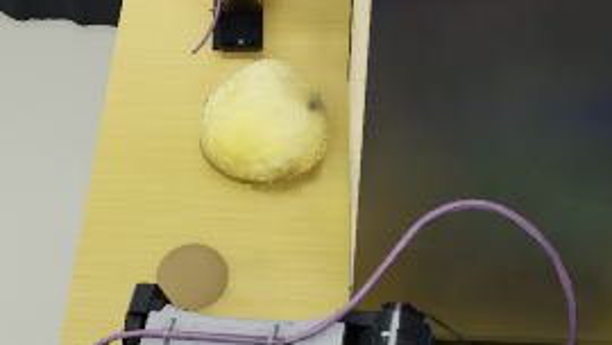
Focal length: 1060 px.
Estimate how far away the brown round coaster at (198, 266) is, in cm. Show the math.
Physical size ~ 9.9 cm
Edge pixels: (170, 251), (217, 299)
Apparent size = sqrt((217 - 170)**2 + (299 - 251)**2) = 67 px
Distance = focal length * physical size / apparent size = 1060 * 9.9 / 67 = 156.6 cm
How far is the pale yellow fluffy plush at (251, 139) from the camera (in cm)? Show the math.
Physical size ~ 19.7 cm
Edge pixels: (215, 172), (314, 84)
Apparent size = sqrt((314 - 215)**2 + (172 - 84)**2) = 132 px
Distance = focal length * physical size / apparent size = 1060 * 19.7 / 132 = 158.2 cm
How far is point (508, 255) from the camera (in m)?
1.109
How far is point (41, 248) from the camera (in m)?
2.383
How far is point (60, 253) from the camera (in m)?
2.373
